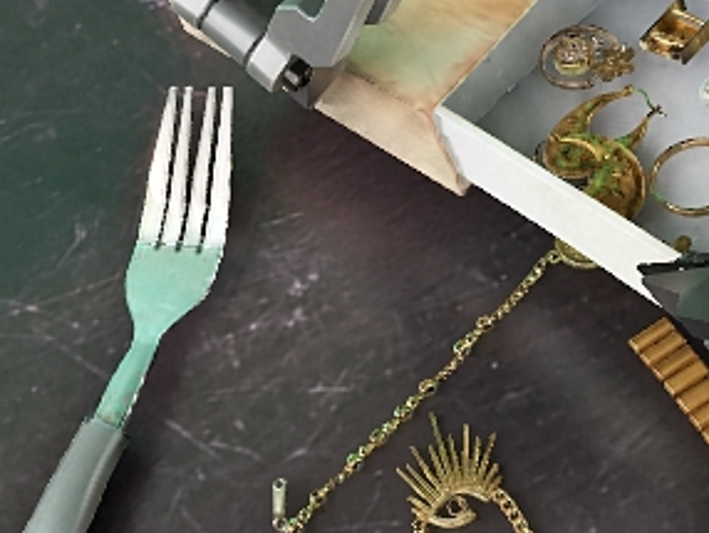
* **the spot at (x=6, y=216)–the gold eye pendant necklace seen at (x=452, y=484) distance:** 5.3 inches
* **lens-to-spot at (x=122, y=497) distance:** 12.6 inches
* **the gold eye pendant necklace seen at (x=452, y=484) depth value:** 11.8 inches
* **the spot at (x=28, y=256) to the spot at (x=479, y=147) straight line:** 5.1 inches
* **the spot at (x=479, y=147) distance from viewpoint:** 11.0 inches
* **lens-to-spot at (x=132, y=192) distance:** 14.1 inches
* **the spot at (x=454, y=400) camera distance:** 12.2 inches
